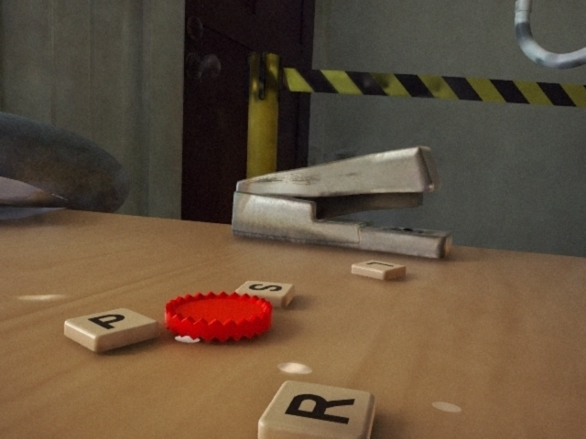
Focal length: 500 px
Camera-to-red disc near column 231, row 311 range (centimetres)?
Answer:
14.9
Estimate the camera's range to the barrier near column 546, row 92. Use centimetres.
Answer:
107.6
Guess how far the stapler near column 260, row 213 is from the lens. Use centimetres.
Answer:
31.7
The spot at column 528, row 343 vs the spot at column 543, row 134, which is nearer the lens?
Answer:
spot at column 528, row 343
